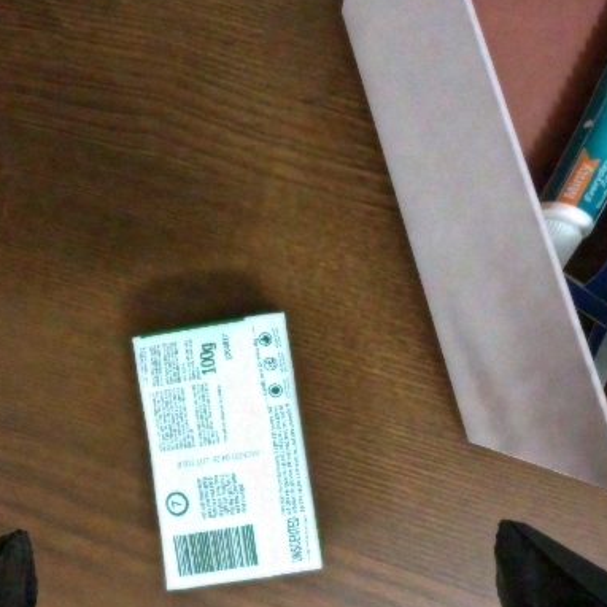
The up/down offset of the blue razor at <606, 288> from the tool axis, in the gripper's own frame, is two centimetres up.
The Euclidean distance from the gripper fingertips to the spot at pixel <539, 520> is fifteen centimetres.
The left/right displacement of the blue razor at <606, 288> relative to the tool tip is twelve centimetres right.
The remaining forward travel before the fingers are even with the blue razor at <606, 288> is ten centimetres.
